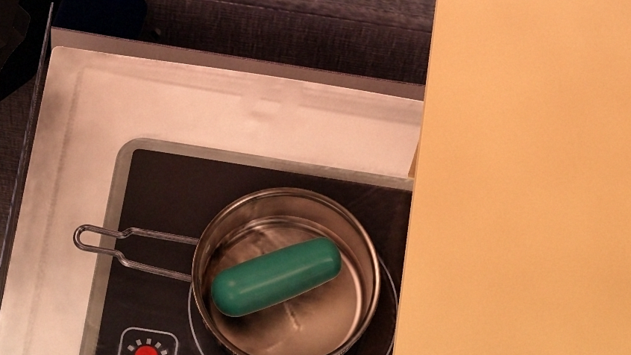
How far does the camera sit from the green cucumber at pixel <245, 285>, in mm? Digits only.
1206

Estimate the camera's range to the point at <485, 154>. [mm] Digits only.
804

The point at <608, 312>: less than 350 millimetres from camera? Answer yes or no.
no

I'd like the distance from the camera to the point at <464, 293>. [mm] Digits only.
783

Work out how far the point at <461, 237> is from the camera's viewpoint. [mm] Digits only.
791

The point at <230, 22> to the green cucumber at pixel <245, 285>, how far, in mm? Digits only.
251

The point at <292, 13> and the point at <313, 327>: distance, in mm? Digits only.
236

